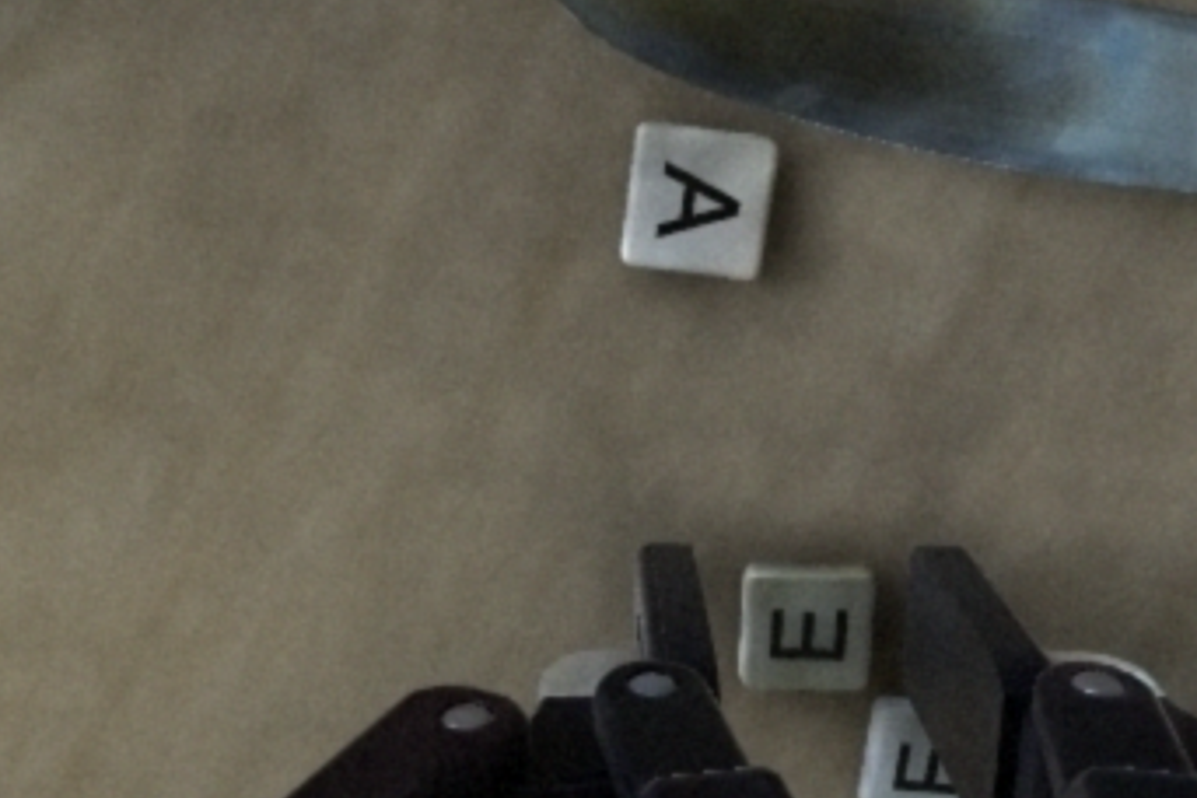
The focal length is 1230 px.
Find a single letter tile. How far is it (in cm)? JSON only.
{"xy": [715, 176], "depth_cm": 16.1}
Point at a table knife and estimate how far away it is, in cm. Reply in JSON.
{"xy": [1072, 99], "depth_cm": 16.0}
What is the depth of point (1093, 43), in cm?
15.8
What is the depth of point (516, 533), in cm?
18.1
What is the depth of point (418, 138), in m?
0.165
